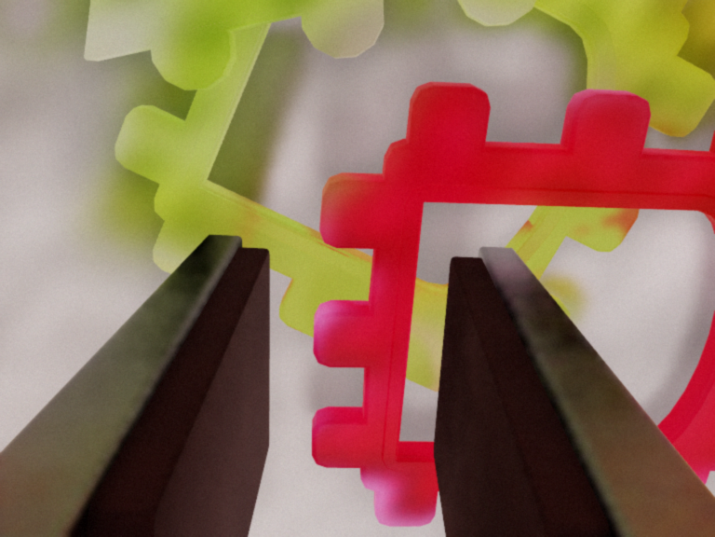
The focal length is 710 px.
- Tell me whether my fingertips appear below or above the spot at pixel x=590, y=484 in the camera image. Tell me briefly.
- The fingertips appear above the spot at pixel x=590, y=484 in the camera image.
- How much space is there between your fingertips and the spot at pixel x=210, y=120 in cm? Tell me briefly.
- Close to 2.9 centimetres.
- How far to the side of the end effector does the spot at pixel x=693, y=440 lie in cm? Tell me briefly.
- 4.0 centimetres right or so.
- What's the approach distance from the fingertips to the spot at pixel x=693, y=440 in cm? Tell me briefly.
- Approximately 0.6 centimetres.
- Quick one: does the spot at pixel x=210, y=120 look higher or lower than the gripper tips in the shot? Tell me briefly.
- The spot at pixel x=210, y=120 is higher in the shot.
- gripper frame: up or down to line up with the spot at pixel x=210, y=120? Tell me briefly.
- It's up in the gripper's frame.
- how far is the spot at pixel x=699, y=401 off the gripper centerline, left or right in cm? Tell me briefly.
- For the spot at pixel x=699, y=401: 4.0 centimetres right.
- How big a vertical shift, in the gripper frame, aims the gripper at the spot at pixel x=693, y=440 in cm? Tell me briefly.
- Go 1.4 centimetres down.
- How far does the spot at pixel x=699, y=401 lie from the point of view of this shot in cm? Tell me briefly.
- Depth: 8.2 centimetres.
